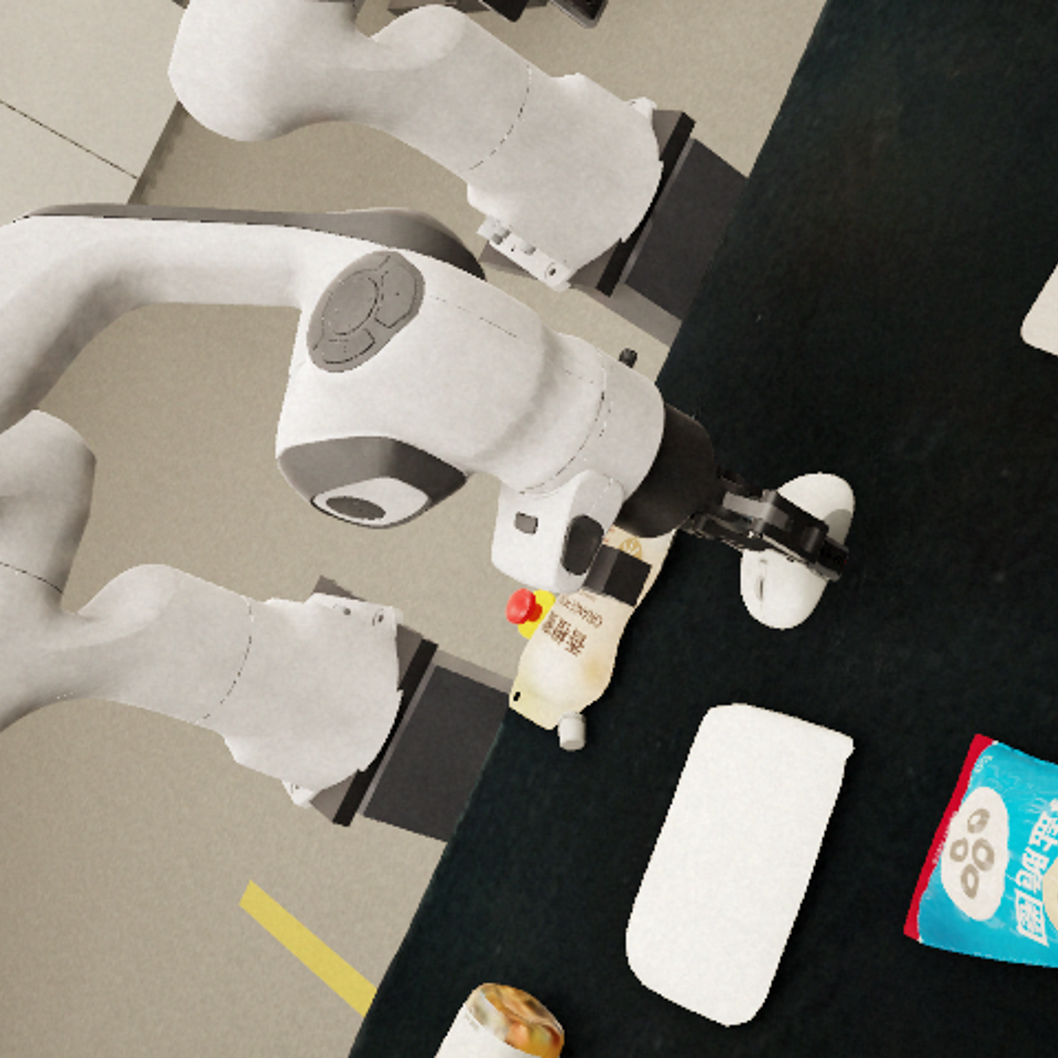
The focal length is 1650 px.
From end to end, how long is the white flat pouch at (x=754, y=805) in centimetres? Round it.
approximately 19 cm

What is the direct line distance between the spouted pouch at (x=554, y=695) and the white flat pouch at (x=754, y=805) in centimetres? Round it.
approximately 24 cm

